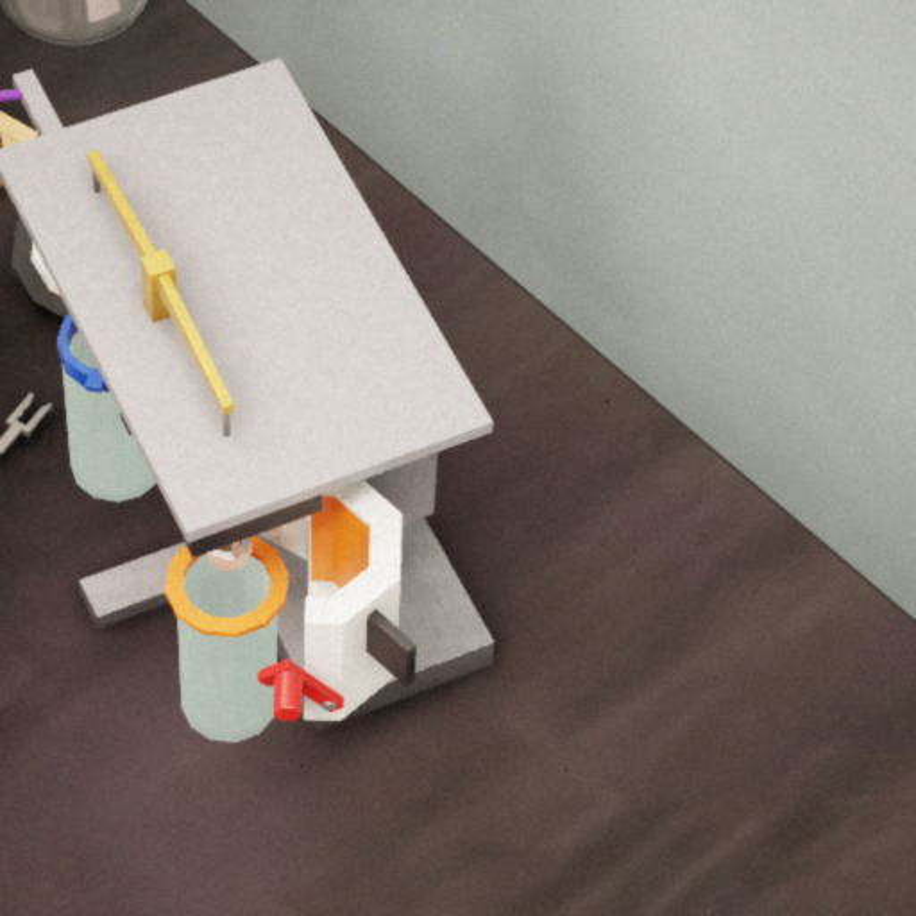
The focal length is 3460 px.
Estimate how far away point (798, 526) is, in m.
1.770
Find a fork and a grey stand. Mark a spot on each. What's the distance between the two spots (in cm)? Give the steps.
Fork: pixel (20, 428), depth ≈ 176.4 cm
Grey stand: pixel (281, 301), depth ≈ 155.7 cm
Difference in the image plane ≈ 15.4 cm
Depth difference = 176.4 - 155.7 = 20.7 cm
Distance = √(difference in the image plane² + depth difference²) = √(15.4² + 20.7²) = 25.8 cm
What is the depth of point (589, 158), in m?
2.201
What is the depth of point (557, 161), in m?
2.233
